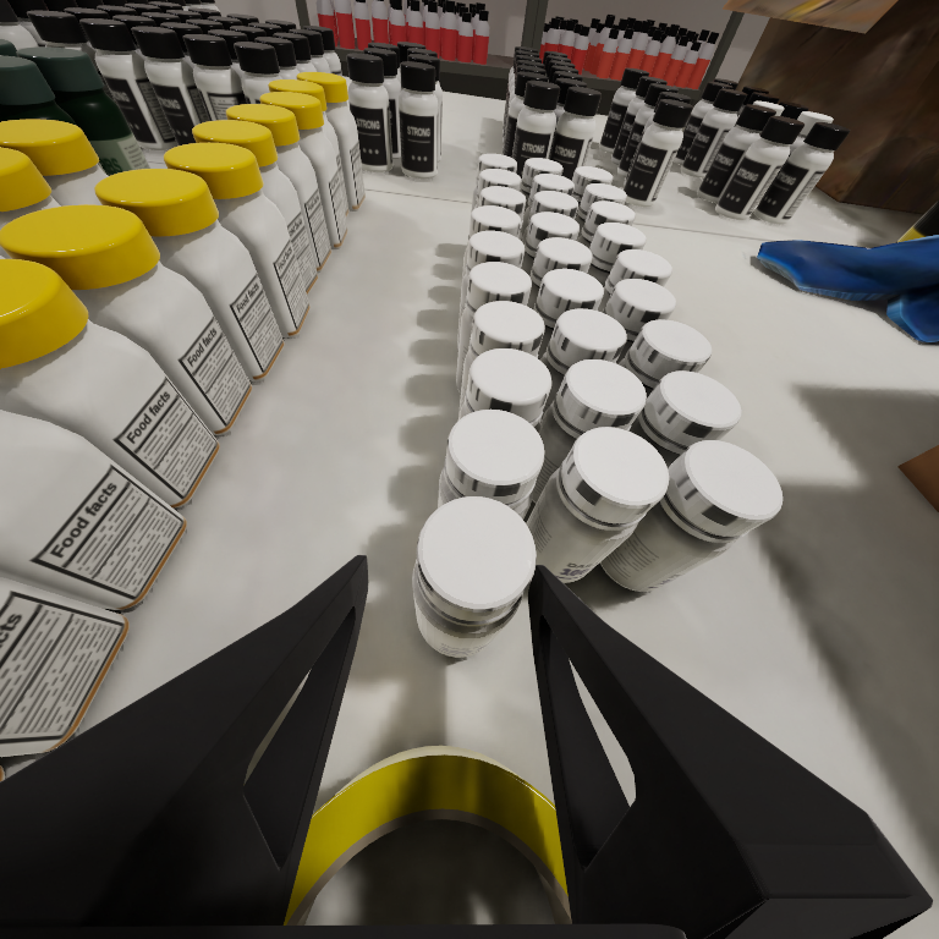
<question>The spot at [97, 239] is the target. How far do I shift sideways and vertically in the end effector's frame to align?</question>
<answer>Aligning the claw with the spot at [97, 239] in gripper coordinates takes 13.4 centimetres to the left and 9.7 centimetres up.</answer>
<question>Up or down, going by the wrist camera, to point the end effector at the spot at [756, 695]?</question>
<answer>Camera frame says down.</answer>
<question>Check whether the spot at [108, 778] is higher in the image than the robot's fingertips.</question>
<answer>No.</answer>
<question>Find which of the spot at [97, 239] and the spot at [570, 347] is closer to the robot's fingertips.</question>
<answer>That would be the spot at [570, 347].</answer>
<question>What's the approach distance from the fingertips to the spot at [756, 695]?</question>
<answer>The spot at [756, 695] is 0.5 centimetres ahead.</answer>
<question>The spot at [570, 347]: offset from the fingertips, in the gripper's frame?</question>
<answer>It's 5.5 centimetres to the right, 5.5 centimetres up and 8.7 centimetres forward.</answer>
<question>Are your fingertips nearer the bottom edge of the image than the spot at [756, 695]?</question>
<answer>No.</answer>
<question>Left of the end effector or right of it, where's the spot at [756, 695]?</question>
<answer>That's right.</answer>
